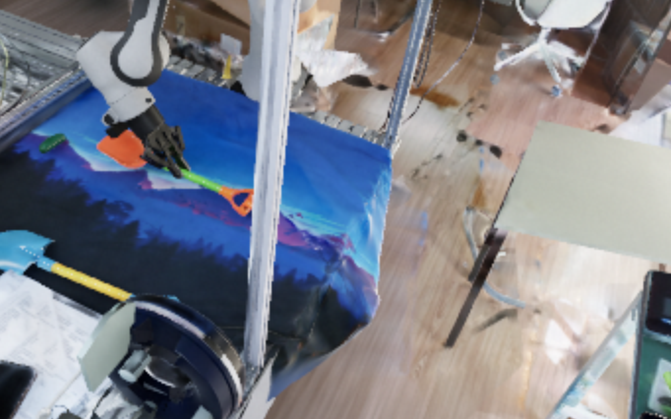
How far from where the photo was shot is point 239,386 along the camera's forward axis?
3.226 ft

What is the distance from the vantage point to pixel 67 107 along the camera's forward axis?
1.68 m

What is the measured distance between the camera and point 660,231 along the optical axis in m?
1.81

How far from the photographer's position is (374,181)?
5.427 ft

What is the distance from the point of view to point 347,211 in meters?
1.56

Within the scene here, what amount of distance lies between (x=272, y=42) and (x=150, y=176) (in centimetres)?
88.9

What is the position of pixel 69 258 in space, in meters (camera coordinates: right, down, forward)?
(-0.538, 0.100, 1.337)

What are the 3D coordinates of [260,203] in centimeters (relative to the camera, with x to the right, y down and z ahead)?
(-10.5, -0.8, 92.0)

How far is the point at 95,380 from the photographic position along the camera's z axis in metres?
0.91

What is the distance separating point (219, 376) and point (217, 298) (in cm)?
37.6

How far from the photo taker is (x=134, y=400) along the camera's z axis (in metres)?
1.08

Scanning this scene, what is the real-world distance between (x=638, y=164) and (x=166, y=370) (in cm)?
165.6

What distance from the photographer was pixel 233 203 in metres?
1.47

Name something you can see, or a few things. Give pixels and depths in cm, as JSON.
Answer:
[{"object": "blue-yellow shovel", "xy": [20, 248], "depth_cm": 130.7}]
